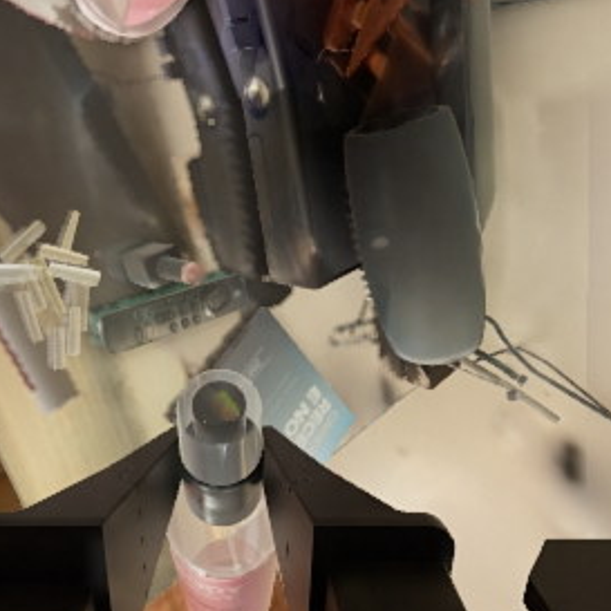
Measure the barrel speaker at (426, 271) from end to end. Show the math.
Real size: about 21.9 cm
Endpoints: (389, 116), (448, 362)
Size in the image = sqrt((448 - 389)^2 + (362 - 116)^2) = 253 px
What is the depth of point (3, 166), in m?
0.33
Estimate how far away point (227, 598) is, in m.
0.18
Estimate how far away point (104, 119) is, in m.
0.37
